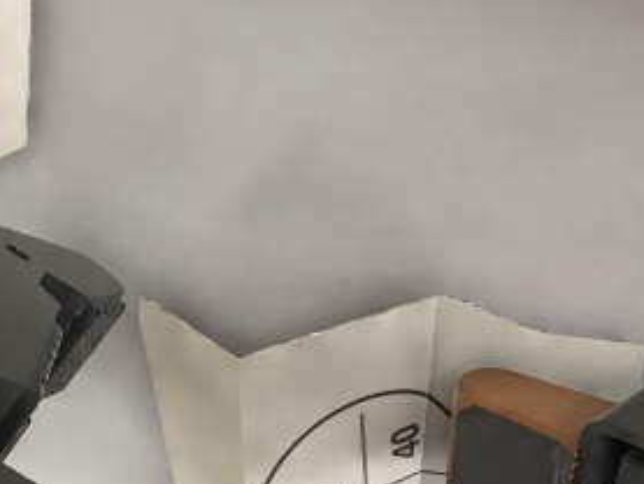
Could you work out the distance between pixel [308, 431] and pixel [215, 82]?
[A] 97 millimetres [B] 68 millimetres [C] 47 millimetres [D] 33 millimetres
[B]
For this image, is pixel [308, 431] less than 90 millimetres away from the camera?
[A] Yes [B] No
[B]
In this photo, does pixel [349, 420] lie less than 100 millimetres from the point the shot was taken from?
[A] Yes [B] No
[B]
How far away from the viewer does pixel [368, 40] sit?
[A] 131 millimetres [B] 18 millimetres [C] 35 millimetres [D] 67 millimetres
[A]
